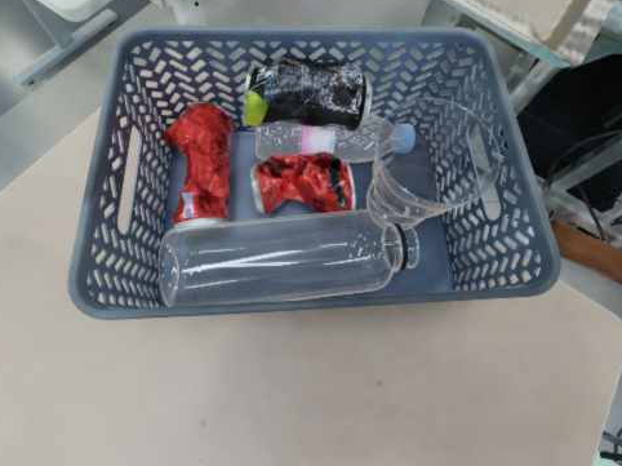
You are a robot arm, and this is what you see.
z offset the crushed red can at (331,192) from the clear plastic bottle at (276,275) ... 53 millimetres
depth to the spot at (142,204) ... 288 millimetres
the crushed red can at (331,192) → the clear plastic bottle at (276,275) length ... 100 millimetres
measured distance the clear plastic cup at (432,133) to the blue-grey basket at (426,284) ... 146 millimetres
viewer distance to the blue-grey basket at (426,284) ... 344 millimetres
